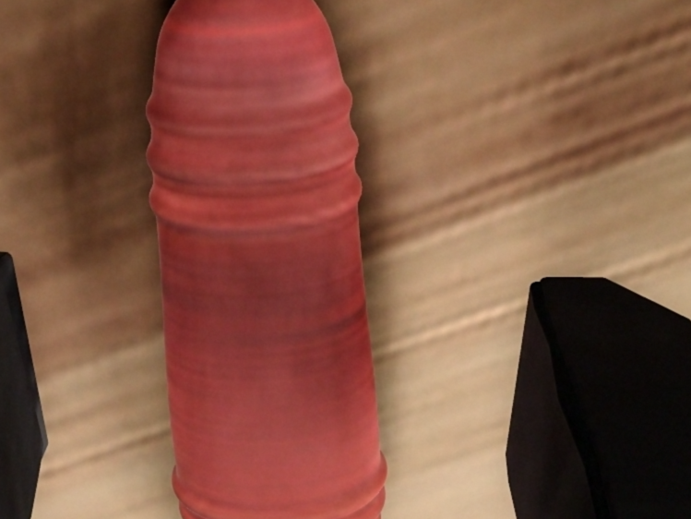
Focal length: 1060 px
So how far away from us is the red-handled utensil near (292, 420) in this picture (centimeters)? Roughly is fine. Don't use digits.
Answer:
ten centimetres
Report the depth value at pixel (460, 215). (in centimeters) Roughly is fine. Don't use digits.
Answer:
eleven centimetres
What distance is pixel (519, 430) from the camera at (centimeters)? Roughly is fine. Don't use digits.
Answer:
nine centimetres
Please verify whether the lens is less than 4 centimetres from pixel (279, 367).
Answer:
no
